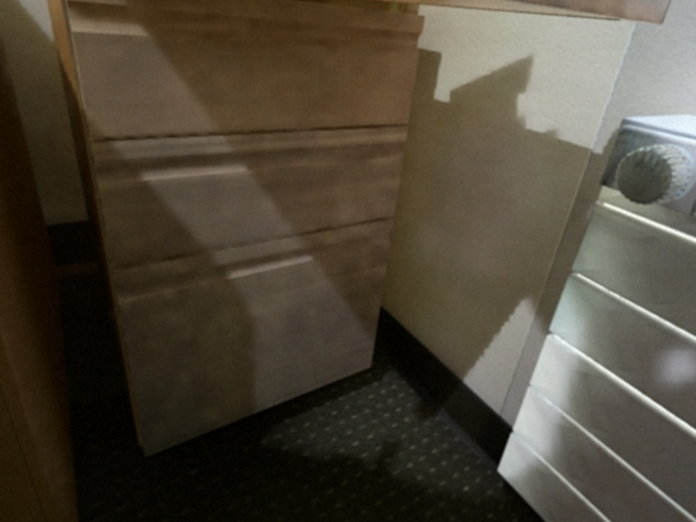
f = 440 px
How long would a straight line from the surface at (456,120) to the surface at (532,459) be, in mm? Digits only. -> 467
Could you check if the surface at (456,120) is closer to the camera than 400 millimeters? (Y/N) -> N
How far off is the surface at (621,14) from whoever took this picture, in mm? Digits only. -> 295
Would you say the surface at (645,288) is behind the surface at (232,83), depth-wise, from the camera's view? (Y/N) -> N
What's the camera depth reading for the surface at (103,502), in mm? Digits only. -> 671
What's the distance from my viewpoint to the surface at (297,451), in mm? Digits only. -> 764
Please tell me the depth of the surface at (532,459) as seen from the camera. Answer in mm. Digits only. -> 513
